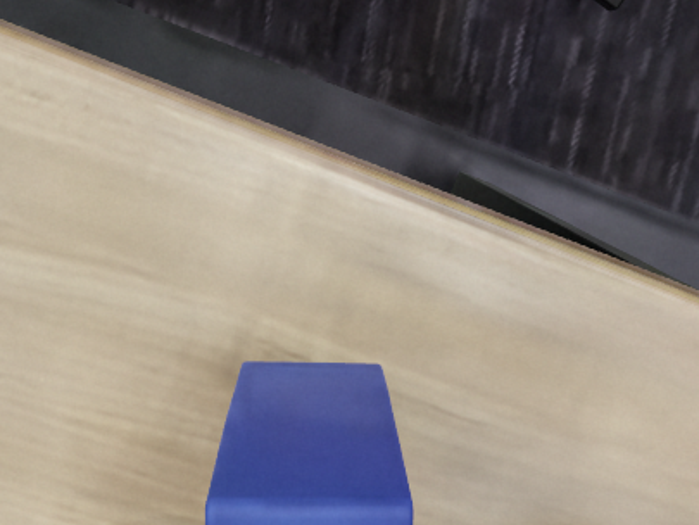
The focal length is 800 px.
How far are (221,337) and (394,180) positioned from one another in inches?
2.76

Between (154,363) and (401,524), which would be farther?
(154,363)

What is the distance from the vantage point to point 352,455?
0.153m

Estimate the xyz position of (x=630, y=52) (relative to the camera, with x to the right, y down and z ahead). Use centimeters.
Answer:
(40.6, -30.2, 119.8)

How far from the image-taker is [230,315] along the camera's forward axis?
24.1cm

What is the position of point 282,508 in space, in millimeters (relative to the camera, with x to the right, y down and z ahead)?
(-12, 42, 135)

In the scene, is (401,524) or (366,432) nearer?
(401,524)

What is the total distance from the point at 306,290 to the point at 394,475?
0.333ft

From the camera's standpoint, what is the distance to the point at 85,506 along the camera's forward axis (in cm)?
25.2

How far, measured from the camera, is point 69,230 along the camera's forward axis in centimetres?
23.3

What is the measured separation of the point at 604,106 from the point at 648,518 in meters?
1.039

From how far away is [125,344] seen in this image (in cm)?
24.1

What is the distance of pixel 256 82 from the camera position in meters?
1.189

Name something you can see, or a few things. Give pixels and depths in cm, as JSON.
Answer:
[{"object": "blue block", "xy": [340, 491], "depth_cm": 13.9}]

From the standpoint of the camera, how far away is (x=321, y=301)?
0.241m

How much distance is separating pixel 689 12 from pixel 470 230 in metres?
1.107

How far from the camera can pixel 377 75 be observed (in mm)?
1191

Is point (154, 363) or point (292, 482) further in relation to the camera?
point (154, 363)
